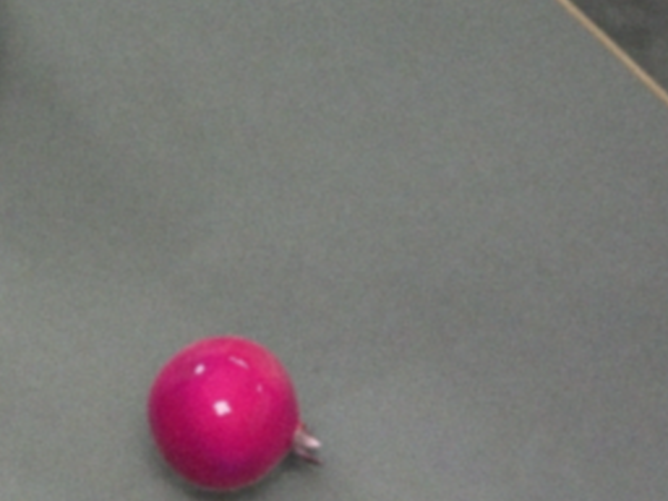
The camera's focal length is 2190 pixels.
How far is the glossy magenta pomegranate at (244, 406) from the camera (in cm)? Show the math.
Physical span ≈ 7.7 cm
Opposite edges: (151, 433), (296, 392)
Span in pixels = √((296 − 151)² + (433 − 392)²) = 151 px
Distance = focal length × physical span / span in pixels = 2190 × 7.7 / 151 = 111.7 cm
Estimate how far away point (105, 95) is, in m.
1.316
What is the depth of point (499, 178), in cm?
126.5
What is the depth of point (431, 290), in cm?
122.1
